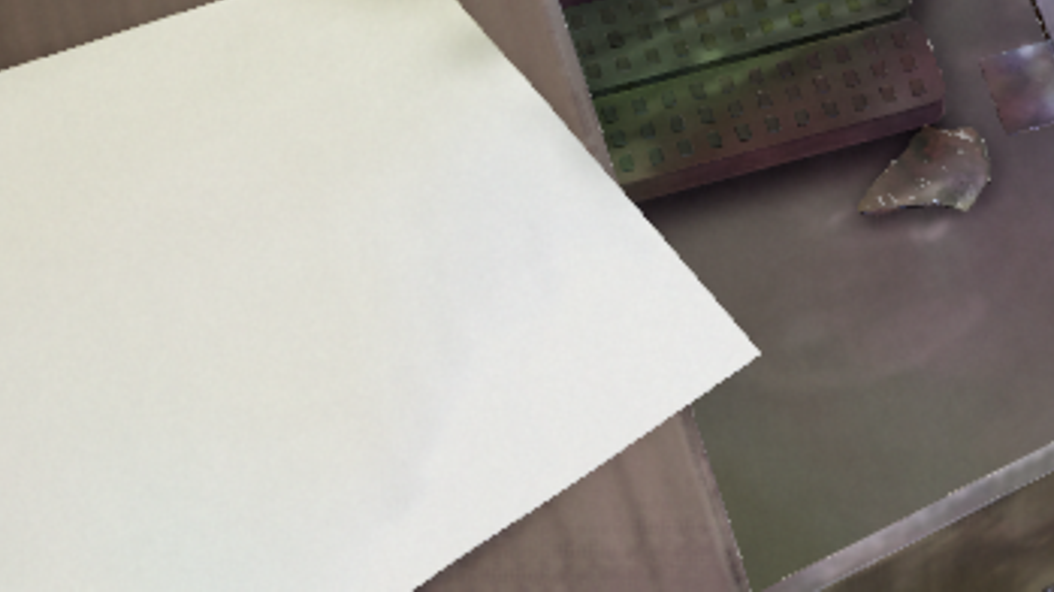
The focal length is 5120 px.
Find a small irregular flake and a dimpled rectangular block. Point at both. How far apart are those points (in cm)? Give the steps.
Small irregular flake: pixel (910, 179), depth ≈ 220.6 cm
Dimpled rectangular block: pixel (853, 89), depth ≈ 221.3 cm
Difference in the image plane ≈ 4.6 cm
Depth difference = 221.3 - 220.6 = 0.7 cm
Distance = √(difference in the image plane² + depth difference²) = √(4.6² + 0.7²) = 4.7 cm
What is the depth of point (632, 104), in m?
2.204
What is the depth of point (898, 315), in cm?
217.2
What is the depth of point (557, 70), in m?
1.937
